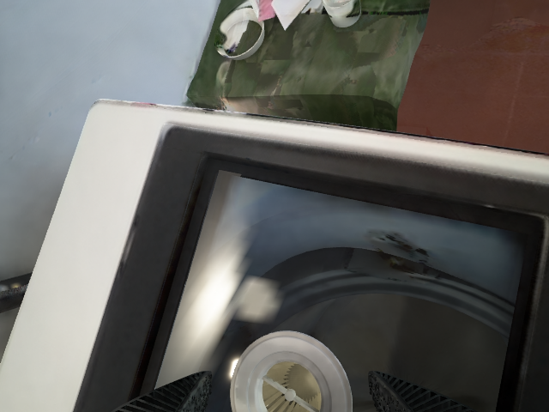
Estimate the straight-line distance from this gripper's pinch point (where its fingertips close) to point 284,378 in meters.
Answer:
0.027

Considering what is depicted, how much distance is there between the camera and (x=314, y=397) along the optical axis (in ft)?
0.709

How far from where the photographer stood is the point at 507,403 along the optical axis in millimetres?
192

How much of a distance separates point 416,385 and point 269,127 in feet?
0.581

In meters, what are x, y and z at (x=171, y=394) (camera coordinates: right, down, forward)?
(-0.043, 0.078, 0.153)

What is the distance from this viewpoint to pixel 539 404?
0.602ft

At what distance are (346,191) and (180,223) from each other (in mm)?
119

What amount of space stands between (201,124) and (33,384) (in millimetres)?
240

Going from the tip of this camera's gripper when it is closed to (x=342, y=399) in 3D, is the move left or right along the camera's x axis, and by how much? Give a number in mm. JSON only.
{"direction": "right", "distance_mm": 25}

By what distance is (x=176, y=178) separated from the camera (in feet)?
0.906

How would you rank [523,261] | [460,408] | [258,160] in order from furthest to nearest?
1. [258,160]
2. [523,261]
3. [460,408]

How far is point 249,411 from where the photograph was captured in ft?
0.622

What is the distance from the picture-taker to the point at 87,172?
31.4 cm

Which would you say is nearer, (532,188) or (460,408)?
(460,408)

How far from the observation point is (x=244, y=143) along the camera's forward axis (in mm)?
262

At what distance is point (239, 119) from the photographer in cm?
26.8

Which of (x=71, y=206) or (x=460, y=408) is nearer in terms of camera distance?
(x=460, y=408)

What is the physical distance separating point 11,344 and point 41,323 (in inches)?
1.46

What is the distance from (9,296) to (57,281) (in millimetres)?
208

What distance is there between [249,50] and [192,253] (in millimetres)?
481

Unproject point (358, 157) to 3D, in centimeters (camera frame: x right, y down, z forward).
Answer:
(5.3, -3.1, 23.3)

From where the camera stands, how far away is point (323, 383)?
0.597 ft

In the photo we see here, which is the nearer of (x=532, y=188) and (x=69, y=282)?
(x=532, y=188)

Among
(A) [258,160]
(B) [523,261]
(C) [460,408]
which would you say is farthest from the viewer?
(A) [258,160]

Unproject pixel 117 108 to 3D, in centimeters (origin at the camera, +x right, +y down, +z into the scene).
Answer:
(-13.5, -8.3, 31.7)

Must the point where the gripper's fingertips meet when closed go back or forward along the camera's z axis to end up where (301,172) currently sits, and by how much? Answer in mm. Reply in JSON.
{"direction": "forward", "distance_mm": 49}

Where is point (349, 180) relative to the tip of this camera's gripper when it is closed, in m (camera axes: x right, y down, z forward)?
(0.040, -0.101, 0.037)
